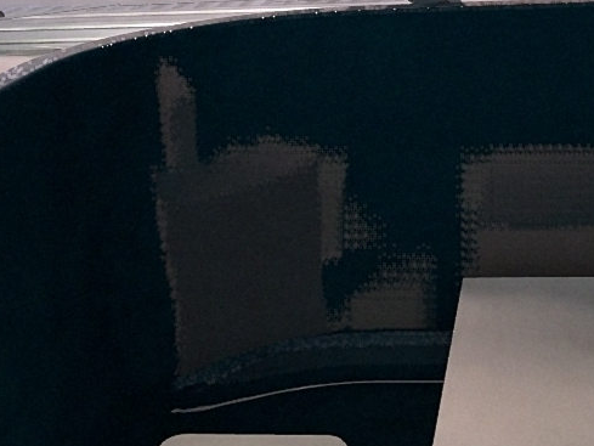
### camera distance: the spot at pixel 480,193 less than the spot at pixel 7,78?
No

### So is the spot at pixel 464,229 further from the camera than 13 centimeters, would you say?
Yes

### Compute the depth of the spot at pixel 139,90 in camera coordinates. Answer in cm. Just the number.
21.9

